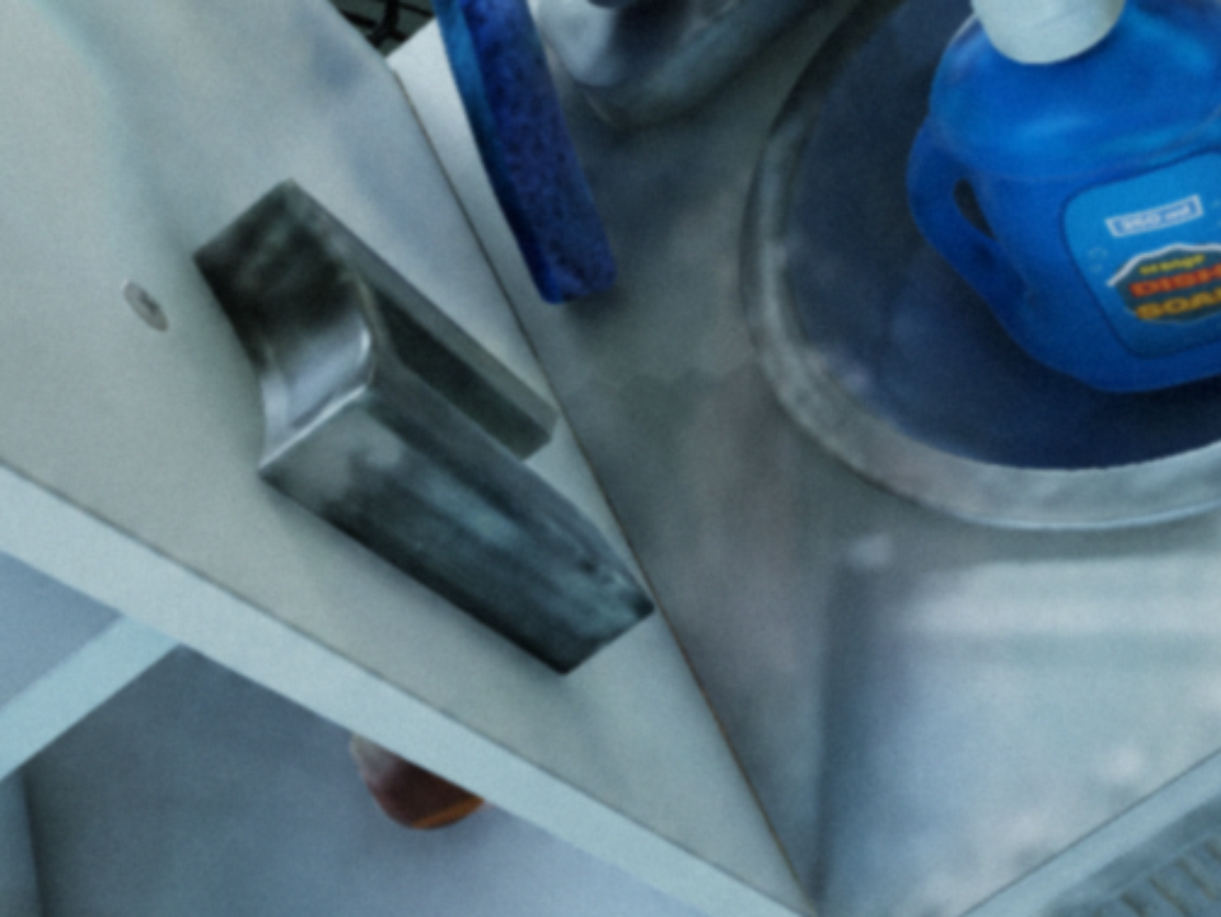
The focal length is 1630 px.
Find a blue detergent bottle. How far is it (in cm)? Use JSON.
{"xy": [1151, 263], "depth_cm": 32.3}
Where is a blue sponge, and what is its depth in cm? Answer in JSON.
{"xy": [565, 237], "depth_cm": 35.6}
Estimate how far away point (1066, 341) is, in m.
0.348
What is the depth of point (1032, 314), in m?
0.349
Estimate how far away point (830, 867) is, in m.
0.287
